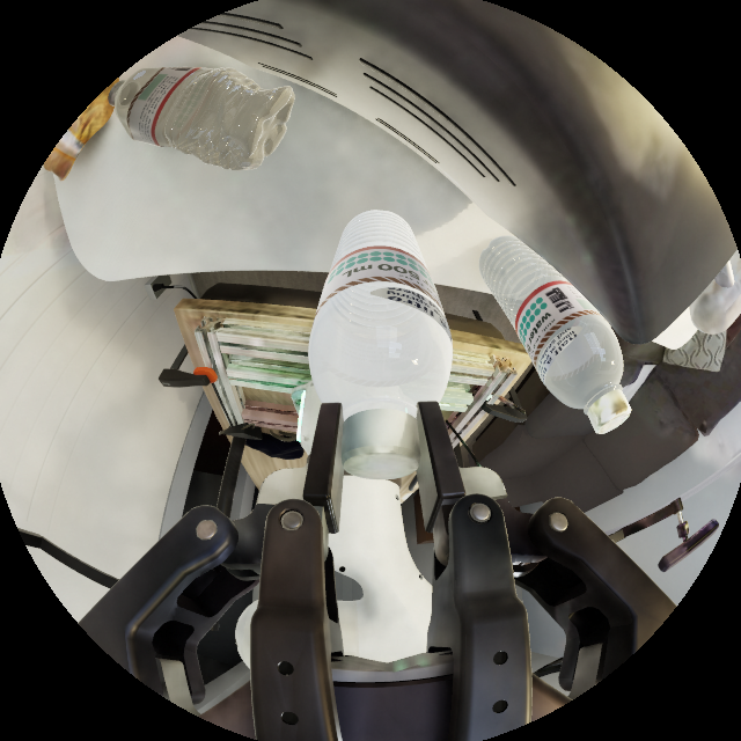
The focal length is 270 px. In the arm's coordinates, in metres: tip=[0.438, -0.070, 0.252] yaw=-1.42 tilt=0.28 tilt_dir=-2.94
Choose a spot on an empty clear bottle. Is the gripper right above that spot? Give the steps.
Empty clear bottle: at (249, 122)
Spot straight below the gripper: (371, 238)
Gap right in the picture ≈ -0.075 m
Gap up in the picture ≈ 0.106 m
Picture right, in the arm's axes = (cos(yaw), sin(yaw)) = (cos(-1.42), sin(-1.42)) = (0.150, -0.989)
Picture up, in the arm's axes = (-sin(yaw), cos(yaw)) = (0.989, 0.150)
Move = gap right · picture right + gap up · picture up = -0.075 · (0.150, -0.989) + 0.106 · (0.989, 0.150) = (0.094, 0.090) m
New position = tip + move = (0.438, -0.070) + (0.094, 0.090) = (0.532, 0.020) m
Distance to move = √(0.094² + 0.090²) = 0.130 m
Lined up (within 0.02 m)? 0.130 ≥ 0.02, so no
